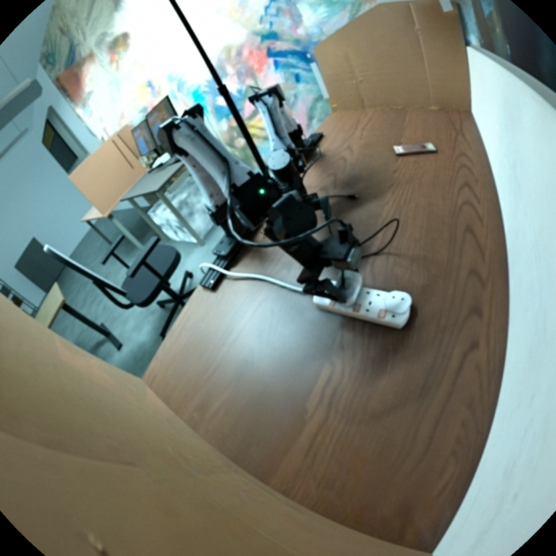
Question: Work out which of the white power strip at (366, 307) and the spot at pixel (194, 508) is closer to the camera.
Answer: spot at pixel (194, 508)

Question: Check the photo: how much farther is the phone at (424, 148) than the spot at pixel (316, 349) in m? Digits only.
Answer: 0.226

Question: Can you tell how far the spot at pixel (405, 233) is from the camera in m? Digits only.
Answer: 0.568

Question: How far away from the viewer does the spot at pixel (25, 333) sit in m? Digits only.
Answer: 0.282

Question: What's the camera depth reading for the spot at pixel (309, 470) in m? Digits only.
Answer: 0.353

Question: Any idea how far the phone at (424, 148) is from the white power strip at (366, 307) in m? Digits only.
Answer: 0.690

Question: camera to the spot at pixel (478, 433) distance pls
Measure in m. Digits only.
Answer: 0.267

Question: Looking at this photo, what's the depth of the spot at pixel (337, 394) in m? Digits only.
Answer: 0.423

